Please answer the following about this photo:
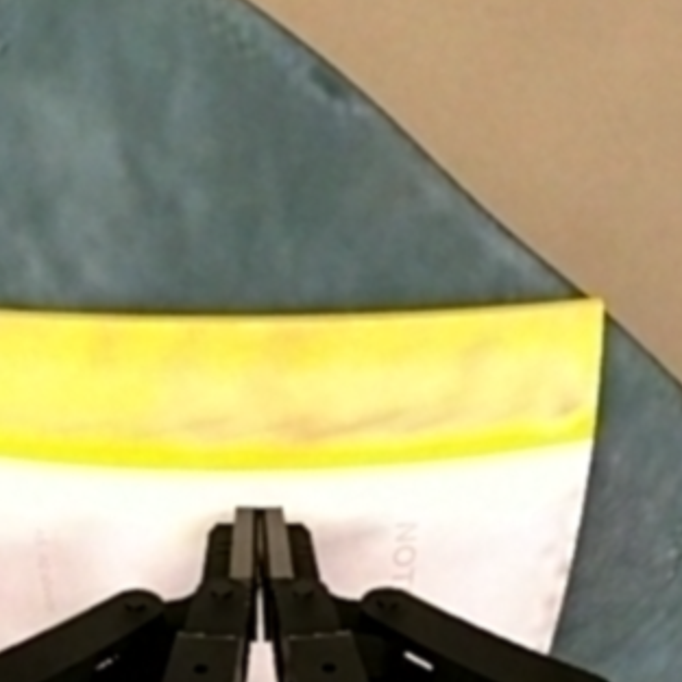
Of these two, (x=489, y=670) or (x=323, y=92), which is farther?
(x=323, y=92)

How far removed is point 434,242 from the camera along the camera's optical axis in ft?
0.564

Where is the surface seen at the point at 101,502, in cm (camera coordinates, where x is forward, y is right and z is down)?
(17.0, -6.9, 5.1)

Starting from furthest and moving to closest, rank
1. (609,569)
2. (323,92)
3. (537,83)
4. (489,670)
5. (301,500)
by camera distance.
(537,83)
(609,569)
(301,500)
(323,92)
(489,670)

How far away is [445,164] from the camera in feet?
2.973

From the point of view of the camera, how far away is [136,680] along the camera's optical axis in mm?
120

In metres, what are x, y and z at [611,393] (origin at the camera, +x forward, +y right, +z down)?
(0.194, 0.091, 0.022)

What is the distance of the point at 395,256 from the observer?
171mm

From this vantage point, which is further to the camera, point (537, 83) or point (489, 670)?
point (537, 83)

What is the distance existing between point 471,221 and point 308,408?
2.79 inches

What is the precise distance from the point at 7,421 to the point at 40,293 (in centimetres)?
4.1

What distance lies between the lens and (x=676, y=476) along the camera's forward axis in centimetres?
20.8

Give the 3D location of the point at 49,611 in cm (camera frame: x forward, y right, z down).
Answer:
(17.6, -9.0, 9.6)

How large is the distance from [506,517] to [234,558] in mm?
91

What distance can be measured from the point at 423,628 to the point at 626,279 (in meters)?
1.020

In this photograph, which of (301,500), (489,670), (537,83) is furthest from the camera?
(537,83)

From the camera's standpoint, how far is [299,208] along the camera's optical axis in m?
0.164

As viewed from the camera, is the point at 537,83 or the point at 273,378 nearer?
the point at 273,378

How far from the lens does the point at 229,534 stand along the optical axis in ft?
0.527

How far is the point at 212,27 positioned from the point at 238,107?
0.025 meters

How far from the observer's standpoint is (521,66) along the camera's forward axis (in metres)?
0.888

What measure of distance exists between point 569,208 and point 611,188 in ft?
0.302

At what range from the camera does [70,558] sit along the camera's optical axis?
172mm
